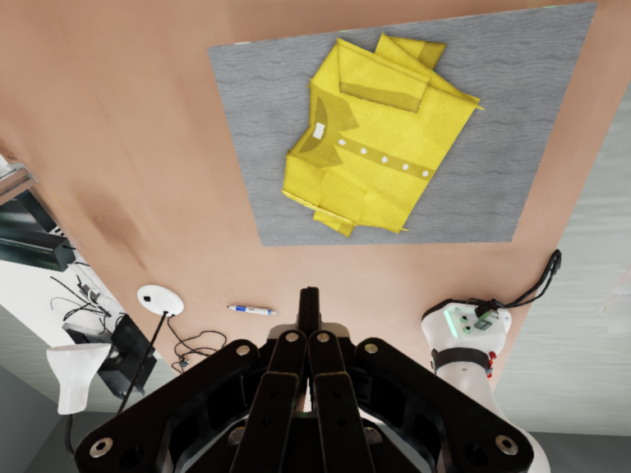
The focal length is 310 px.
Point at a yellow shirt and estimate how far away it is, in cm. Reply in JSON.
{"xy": [339, 163], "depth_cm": 50.1}
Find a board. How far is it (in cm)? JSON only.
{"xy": [542, 43], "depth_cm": 38.8}
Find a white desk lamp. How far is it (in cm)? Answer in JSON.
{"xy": [68, 364], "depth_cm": 61.7}
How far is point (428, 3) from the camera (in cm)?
44.6
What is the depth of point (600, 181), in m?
1.343
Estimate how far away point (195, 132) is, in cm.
60.3
